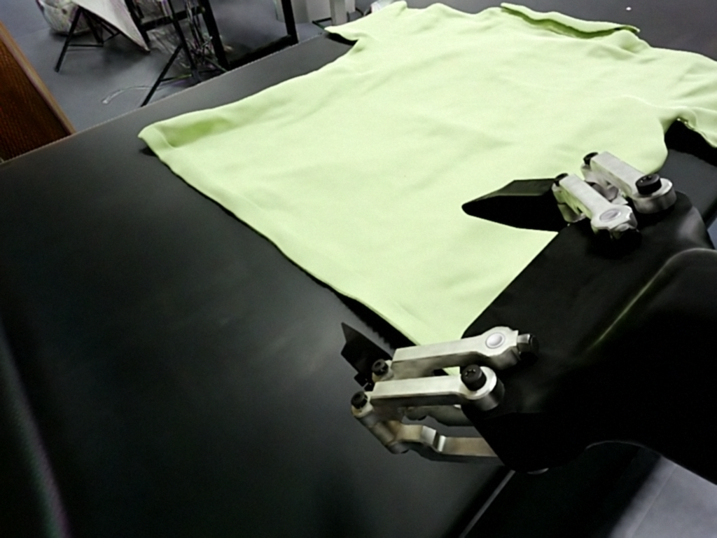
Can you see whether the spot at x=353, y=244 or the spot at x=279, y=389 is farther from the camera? spot at x=353, y=244
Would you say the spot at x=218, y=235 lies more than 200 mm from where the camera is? yes
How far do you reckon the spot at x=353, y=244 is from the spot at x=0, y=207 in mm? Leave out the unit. 374
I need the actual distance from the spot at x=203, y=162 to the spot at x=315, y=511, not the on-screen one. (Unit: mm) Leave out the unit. 356
